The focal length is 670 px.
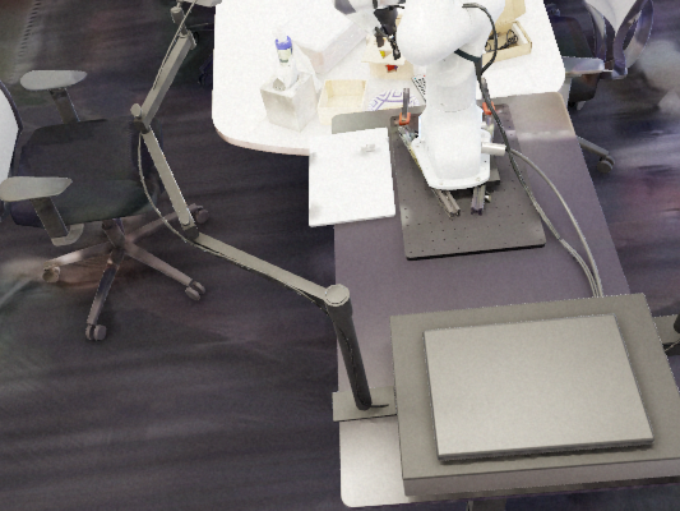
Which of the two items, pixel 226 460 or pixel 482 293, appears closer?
pixel 482 293

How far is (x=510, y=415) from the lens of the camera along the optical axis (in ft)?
3.63

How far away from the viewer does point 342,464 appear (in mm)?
1208

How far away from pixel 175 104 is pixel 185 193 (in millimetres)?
631

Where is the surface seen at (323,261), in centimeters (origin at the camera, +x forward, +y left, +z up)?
(262.4, 6.4, -2.2)

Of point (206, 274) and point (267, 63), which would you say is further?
point (206, 274)

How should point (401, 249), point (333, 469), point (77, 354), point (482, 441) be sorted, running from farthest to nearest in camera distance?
point (77, 354) > point (333, 469) > point (401, 249) > point (482, 441)

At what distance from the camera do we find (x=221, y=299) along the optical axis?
258.0 centimetres

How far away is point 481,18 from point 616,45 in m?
1.10

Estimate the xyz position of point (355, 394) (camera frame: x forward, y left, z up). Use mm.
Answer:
(1206, -28, -249)

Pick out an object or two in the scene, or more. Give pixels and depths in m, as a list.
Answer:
- tissue box (294, 110): 1.904 m
- office chair (106, 166): 2.270 m
- plastic bin (352, 35): 2.135 m

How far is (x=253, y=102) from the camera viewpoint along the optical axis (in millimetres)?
2084

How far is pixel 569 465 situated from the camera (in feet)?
3.50

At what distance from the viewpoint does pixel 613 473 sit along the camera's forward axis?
1098 millimetres

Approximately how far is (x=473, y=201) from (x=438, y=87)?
262 millimetres

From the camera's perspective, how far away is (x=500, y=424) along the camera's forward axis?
1101 millimetres

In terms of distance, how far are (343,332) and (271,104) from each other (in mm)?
1083

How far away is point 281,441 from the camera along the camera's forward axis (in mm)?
2199
